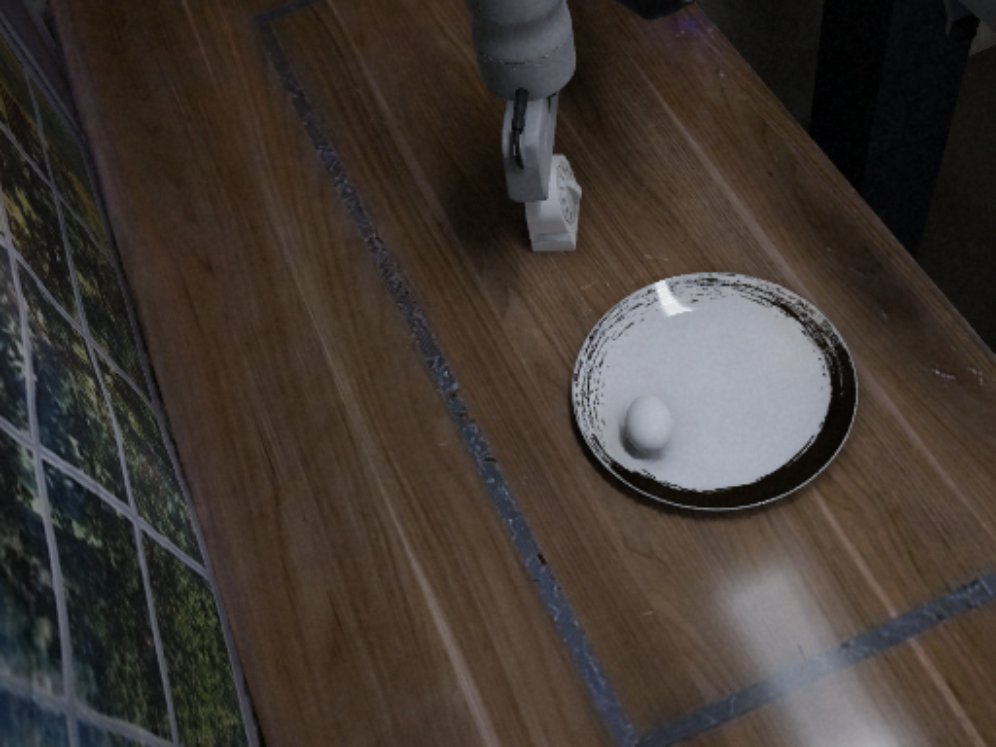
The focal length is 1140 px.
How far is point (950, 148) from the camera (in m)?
2.304
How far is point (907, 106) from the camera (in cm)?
156.5
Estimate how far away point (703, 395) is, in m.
1.068
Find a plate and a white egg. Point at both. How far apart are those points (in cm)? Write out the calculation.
Plate: at (769, 370), depth ≈ 107.2 cm
White egg: at (654, 434), depth ≈ 101.0 cm
Difference in the image plane ≈ 13.0 cm
Depth difference = 107.2 - 101.0 = 6.2 cm
Total distance = sqrt(difference in the image plane^2 + depth difference^2) = sqrt(13.0^2 + 6.2^2) = 14.4 cm
